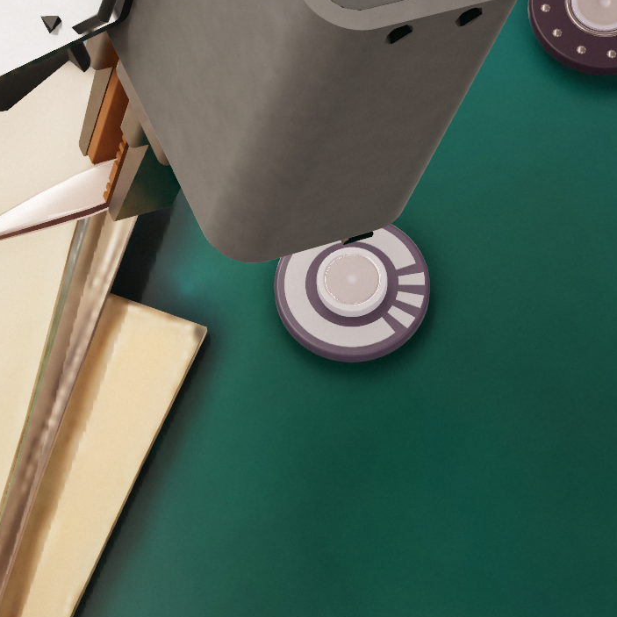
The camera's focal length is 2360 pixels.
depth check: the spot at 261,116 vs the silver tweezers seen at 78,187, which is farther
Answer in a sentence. Between the spot at 261,116 and the silver tweezers seen at 78,187, the object deeper in the scene is the silver tweezers seen at 78,187.
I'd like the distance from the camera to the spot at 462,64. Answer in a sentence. The camera sees the spot at 462,64 at a depth of 43.6 centimetres.
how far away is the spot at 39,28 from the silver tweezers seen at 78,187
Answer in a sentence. The Euclidean distance from the silver tweezers seen at 78,187 to the spot at 39,28 measures 9.3 centimetres.
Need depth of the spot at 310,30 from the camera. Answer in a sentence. In this image, the depth of the spot at 310,30 is roughly 41.1 centimetres.
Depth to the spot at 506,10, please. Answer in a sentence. Relative to the camera, the spot at 506,10 sits at a depth of 42.6 centimetres.
